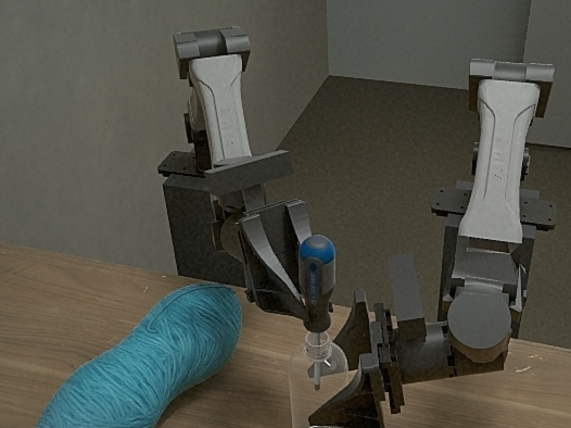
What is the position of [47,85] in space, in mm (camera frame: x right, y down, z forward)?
(-524, -284, 1668)

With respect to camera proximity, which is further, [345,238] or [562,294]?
[345,238]

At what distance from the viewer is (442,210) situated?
3.956 ft

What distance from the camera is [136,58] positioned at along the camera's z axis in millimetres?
1997

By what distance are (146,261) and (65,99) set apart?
631mm

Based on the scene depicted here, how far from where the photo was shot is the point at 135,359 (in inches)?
33.72

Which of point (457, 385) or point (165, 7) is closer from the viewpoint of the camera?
point (457, 385)

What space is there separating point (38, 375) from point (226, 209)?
0.334 m

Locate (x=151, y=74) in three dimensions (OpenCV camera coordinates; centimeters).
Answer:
(-37.1, -38.8, 208.4)

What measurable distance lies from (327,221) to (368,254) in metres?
0.246

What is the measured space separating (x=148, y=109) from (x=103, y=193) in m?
0.296

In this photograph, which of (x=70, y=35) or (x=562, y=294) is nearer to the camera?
(x=70, y=35)

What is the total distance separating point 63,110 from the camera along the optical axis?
1.736 meters

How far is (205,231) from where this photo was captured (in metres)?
1.356

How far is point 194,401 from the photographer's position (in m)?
0.912

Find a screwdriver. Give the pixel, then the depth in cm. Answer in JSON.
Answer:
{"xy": [314, 274], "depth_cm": 67.4}

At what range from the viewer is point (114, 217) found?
2.013 metres

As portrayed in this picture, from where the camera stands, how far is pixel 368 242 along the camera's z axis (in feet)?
8.470

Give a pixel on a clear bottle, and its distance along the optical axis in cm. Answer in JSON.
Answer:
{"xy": [308, 391], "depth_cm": 75.0}
